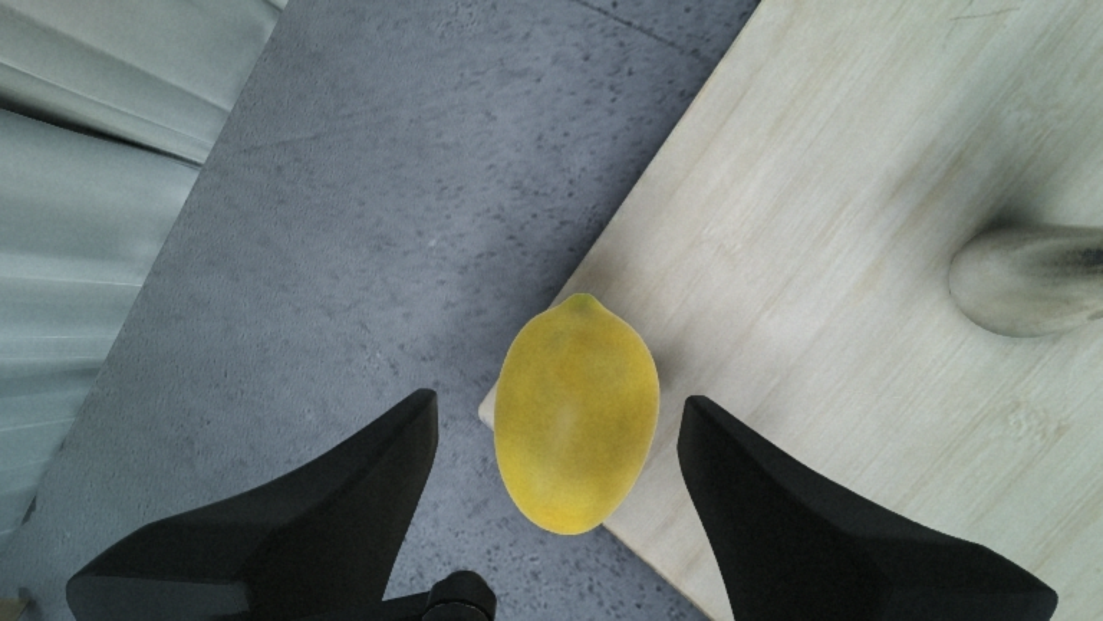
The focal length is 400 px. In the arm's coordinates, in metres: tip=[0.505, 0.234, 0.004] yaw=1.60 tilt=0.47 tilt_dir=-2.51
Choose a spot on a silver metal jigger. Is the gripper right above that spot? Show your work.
Silver metal jigger: pixel (1054, 296)
Going straight down, the gripper lands at: (595, 386)
Error right in the image ≈ 0.142 m
Error up in the image ≈ 0.041 m
Image right, in the arm's axes = (cos(yaw), sin(yaw)) = (cos(1.60), sin(1.60)) = (-0.029, 1.000)
Image up, in the arm's axes = (-sin(yaw), cos(yaw)) = (-1.000, -0.029)
Move = error right · image right + error up · image up = 0.142 · (-0.029, 1.000) + 0.041 · (-1.000, -0.029) = (-0.045, 0.141) m
Target = tip + move = (0.505, 0.234) + (-0.045, 0.141) = (0.460, 0.375) m
Distance to move = √((-0.045)² + 0.141²) = 0.148 m
Lined up (within 0.02 m)? 0.148 ≥ 0.02, so no
